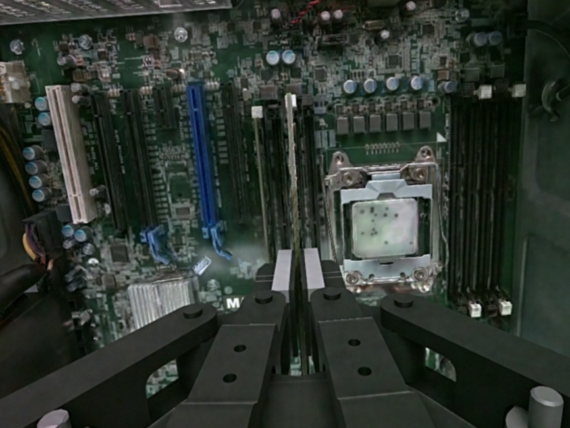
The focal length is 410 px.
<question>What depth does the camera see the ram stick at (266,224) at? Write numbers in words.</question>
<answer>two hundred forty-six millimetres</answer>
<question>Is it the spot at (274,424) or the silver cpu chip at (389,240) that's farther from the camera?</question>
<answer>the silver cpu chip at (389,240)</answer>
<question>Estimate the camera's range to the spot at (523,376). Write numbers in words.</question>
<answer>seventy-six millimetres</answer>
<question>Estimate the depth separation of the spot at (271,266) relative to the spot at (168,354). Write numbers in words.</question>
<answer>fifty-two millimetres</answer>
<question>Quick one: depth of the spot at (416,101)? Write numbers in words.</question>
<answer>two hundred fifty-five millimetres</answer>
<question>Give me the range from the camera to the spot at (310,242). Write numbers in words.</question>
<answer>two hundred eighty-three millimetres</answer>
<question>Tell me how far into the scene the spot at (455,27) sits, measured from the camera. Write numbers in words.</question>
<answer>two hundred forty-three millimetres</answer>
